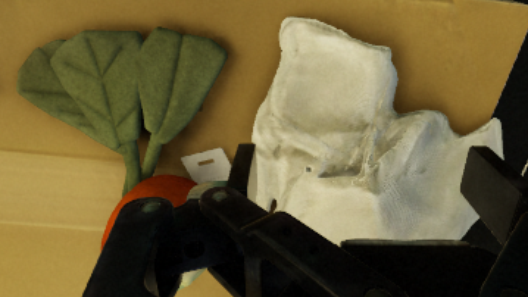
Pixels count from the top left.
In the gripper frame, the vertical correction needed to align with pixel (352, 196) is 6 cm down.
The gap from the gripper tips to the plush radish at (80, 81) is around 19 cm.
The side-to-side move that centers the gripper on pixel (400, 125) is 5 cm to the right.
Along where the gripper points, the separation between its tips and pixel (352, 196) is 6 cm.
